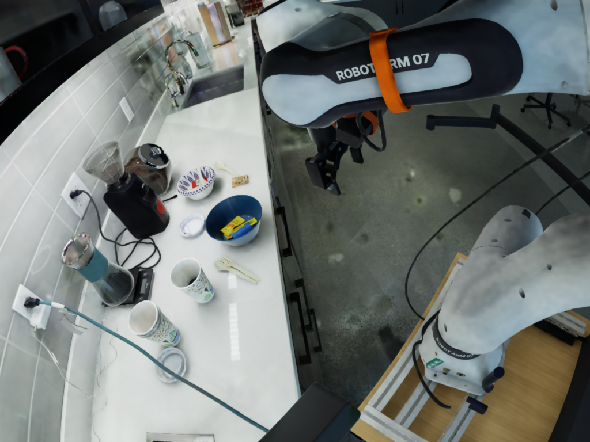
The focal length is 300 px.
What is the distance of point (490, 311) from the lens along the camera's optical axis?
28.5 centimetres

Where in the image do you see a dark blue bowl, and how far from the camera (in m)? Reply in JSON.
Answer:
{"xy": [248, 211], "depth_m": 0.927}

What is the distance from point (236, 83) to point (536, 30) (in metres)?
2.291

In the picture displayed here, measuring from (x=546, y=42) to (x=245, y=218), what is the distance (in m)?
0.878

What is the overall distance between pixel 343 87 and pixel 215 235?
703 millimetres

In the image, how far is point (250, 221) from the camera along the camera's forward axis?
2.992 feet

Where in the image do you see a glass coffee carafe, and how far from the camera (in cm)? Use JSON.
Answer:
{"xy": [110, 276], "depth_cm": 73.2}

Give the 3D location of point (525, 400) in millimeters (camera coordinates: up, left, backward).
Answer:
(-447, -573, -493)

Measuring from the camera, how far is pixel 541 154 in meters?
0.325

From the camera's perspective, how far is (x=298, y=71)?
0.243m

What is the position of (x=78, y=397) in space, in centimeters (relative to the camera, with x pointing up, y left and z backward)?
(-46.9, 57.4, -55.0)

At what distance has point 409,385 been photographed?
61.6 cm

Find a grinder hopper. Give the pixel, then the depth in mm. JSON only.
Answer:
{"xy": [91, 160], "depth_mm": 735}

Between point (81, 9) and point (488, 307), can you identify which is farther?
point (81, 9)

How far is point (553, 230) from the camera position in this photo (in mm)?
250

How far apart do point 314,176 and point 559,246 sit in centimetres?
37.6

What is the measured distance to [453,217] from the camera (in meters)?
0.512

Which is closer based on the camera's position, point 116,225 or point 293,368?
point 293,368

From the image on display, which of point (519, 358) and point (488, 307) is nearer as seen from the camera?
point (488, 307)

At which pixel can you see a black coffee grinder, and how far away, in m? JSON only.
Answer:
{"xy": [125, 188], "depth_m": 0.831}

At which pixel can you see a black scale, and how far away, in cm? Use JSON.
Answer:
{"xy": [143, 289], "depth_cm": 80.8}

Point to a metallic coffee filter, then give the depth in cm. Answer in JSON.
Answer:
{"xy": [72, 255], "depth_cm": 67.6}

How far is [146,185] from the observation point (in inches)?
35.77
